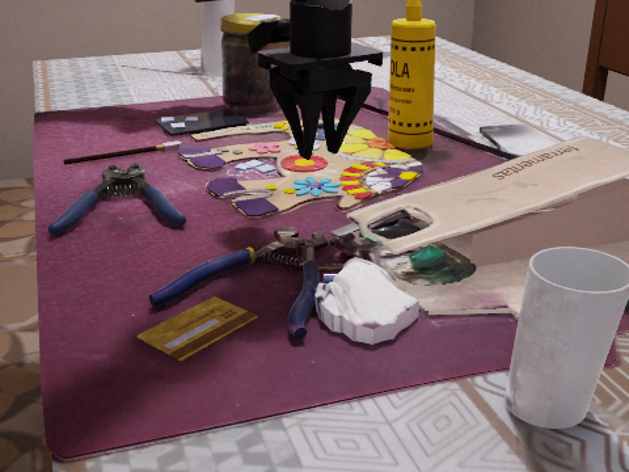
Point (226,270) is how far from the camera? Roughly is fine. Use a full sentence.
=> In this image, the depth of point (226,270) is roughly 73 centimetres.
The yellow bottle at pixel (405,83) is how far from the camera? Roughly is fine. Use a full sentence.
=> In this image, the depth of the yellow bottle at pixel (405,83) is roughly 102 centimetres.
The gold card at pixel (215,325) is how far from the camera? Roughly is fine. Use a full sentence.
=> In this image, the depth of the gold card at pixel (215,325) is roughly 64 centimetres.
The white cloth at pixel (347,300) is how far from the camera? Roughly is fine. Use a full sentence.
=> In this image, the depth of the white cloth at pixel (347,300) is roughly 64 centimetres.
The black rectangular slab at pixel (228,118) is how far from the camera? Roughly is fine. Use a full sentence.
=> In this image, the depth of the black rectangular slab at pixel (228,118) is roughly 117 centimetres.
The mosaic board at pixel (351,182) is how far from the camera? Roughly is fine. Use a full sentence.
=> In this image, the depth of the mosaic board at pixel (351,182) is roughly 93 centimetres.
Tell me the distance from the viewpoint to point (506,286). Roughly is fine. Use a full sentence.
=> Seen from the camera, point (506,286) lies at a depth of 70 centimetres.
